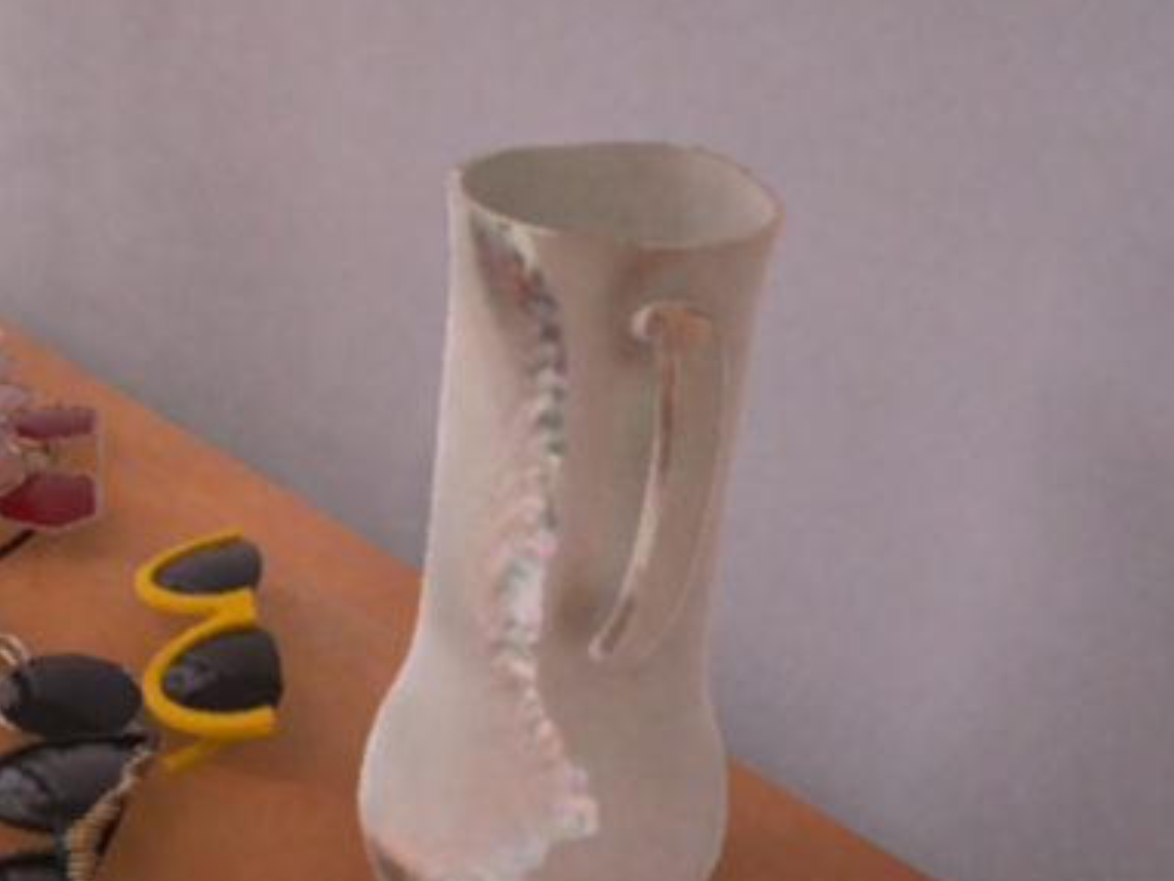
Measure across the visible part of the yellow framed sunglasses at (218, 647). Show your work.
Real span ≈ 4.1 cm
Edges: (151, 660), (273, 637)
Span in the image = √((273 - 151)² + (660 - 637)²) = 124 px
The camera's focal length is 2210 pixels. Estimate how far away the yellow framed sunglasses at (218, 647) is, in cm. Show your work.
Distance from the camera = focal length × real span / span in the image = 2210 × 4.1 / 124 = 73.1 cm
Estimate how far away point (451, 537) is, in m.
0.58
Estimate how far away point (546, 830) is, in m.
0.59
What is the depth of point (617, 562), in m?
0.56
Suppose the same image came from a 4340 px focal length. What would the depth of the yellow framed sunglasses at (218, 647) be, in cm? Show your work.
Distance from the camera = focal length × real span / span in the image = 4340 × 4.1 / 124 = 143.5 cm
